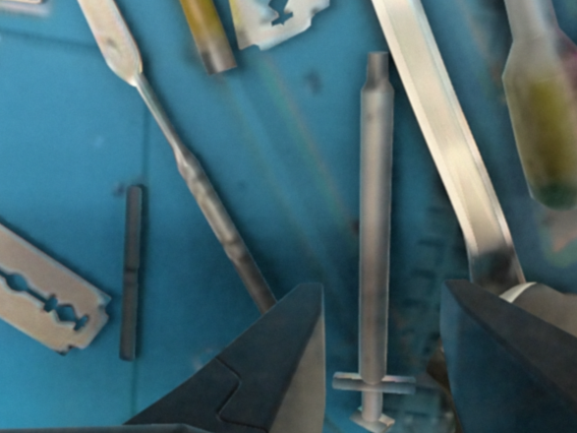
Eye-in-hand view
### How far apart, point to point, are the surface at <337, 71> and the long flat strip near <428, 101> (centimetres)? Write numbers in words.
two centimetres

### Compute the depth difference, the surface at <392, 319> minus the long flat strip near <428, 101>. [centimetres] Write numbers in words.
three centimetres

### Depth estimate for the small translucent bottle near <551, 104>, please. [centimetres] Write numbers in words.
eleven centimetres

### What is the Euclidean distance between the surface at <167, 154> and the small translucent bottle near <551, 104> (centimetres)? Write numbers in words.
eight centimetres

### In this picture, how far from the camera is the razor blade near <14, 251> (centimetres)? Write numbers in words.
fourteen centimetres

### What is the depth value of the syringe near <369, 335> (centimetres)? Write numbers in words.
fourteen centimetres

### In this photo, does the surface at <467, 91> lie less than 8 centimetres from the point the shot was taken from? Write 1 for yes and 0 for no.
0

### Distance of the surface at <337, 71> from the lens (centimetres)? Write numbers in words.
thirteen centimetres

